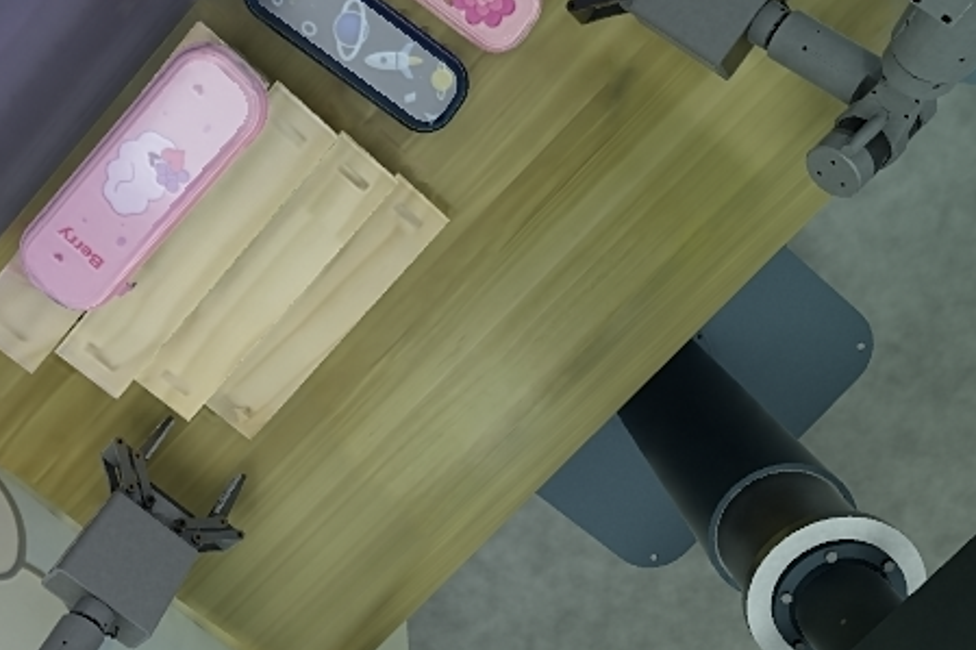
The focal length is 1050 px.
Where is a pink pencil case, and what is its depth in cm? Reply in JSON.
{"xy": [94, 205], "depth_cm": 73.7}
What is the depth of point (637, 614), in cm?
203.2
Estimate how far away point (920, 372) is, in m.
1.880
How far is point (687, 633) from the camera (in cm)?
204.9
